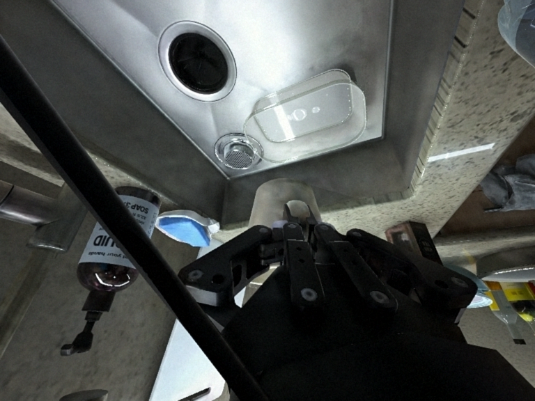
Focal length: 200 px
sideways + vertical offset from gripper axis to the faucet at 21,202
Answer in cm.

Left 30.1 cm; down 1.3 cm.

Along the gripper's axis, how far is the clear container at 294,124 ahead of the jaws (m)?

0.276 m.

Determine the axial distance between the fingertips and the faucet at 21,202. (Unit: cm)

6.7 cm.

